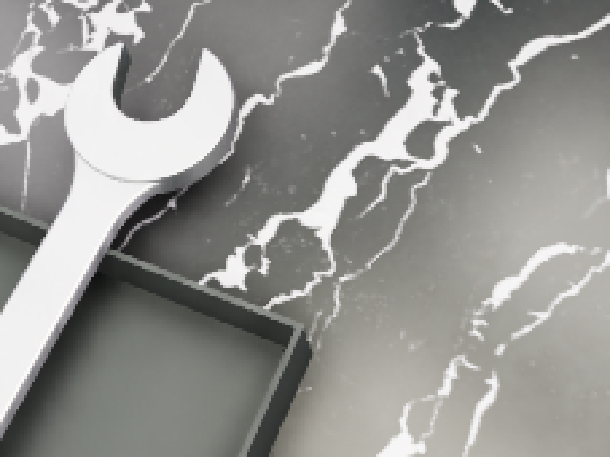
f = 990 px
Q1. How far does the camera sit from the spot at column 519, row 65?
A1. 29.5 centimetres

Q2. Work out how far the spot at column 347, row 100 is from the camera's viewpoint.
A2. 29.6 centimetres

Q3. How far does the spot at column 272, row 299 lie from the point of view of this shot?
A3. 27.4 centimetres

